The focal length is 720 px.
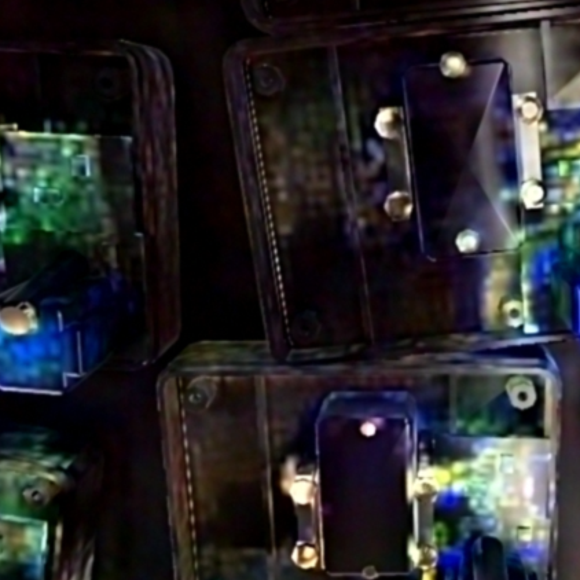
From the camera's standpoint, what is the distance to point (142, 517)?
208 millimetres

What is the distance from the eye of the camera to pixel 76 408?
0.203 m

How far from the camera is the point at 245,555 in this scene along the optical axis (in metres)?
0.191

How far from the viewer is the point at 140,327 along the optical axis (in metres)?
0.167

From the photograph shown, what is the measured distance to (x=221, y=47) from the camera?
17.2 centimetres

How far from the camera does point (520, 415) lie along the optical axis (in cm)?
16.7

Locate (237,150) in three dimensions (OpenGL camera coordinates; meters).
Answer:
(-0.010, 0.030, -0.159)

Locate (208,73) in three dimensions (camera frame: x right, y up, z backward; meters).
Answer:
(-0.018, 0.051, -0.174)

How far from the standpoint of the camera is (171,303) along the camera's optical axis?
18.0 cm

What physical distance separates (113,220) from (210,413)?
53mm

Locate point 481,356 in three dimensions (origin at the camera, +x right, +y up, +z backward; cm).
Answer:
(4.5, -1.5, -16.2)

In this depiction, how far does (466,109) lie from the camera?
0.138m

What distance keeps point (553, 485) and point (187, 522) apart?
3.57 inches

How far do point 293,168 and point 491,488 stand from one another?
8.7 centimetres

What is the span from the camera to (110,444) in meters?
0.204
